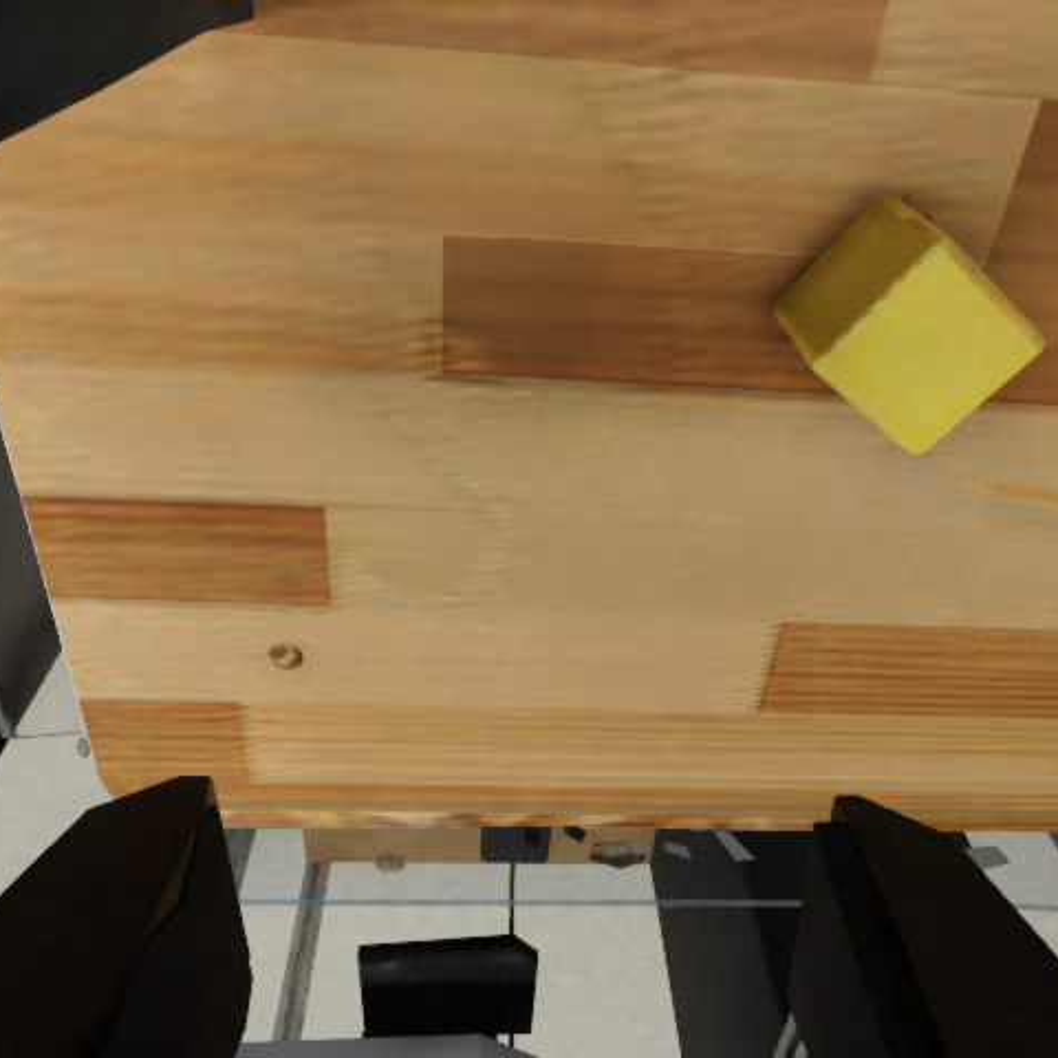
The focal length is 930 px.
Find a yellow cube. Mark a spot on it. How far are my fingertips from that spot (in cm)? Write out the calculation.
Where the fingertips would meet: at (520, 895), depth ≈ 8.8 cm
Yellow cube: at (948, 344), depth ≈ 15.9 cm
Ahead = object depth - fingertip depth = 15.9 - 8.8 = 7.1 cm
Right of the fingertips ≈ 7.1 cm
Down from the fingertips ≈ -6.6 cm
Distance = √(ahead² + right² + down²) = √(7.1² + 7.1² + (-6.6)²) = 12.0 cm
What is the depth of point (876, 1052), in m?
0.065
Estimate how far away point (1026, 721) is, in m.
0.255
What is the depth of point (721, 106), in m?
0.164
